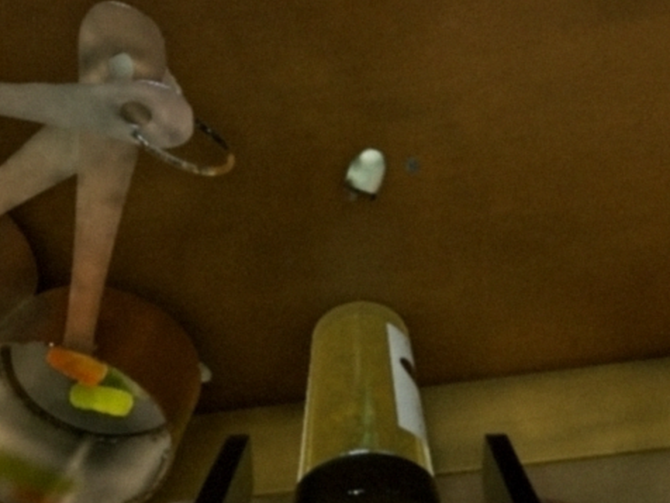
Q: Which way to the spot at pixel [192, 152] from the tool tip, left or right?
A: Left.
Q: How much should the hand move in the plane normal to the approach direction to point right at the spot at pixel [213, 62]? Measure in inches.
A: Left 1.9 in / up 4.9 in.
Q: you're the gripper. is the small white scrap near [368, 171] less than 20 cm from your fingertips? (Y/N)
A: Y.
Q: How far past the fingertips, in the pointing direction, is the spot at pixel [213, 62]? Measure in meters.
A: ~0.018 m.
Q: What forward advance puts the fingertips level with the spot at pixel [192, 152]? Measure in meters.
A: ~0.026 m.
